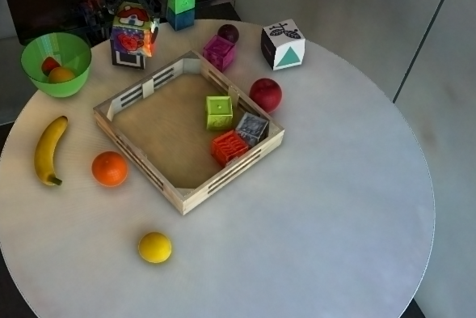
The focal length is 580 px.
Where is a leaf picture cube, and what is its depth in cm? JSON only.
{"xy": [282, 39], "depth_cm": 132.5}
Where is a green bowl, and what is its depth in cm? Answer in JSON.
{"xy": [33, 53], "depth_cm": 129.0}
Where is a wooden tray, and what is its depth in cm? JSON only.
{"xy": [151, 117], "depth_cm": 127.8}
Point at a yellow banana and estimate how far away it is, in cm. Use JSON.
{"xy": [40, 158], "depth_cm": 116.7}
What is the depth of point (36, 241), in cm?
110.8
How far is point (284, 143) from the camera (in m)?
1.268
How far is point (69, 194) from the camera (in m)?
1.168
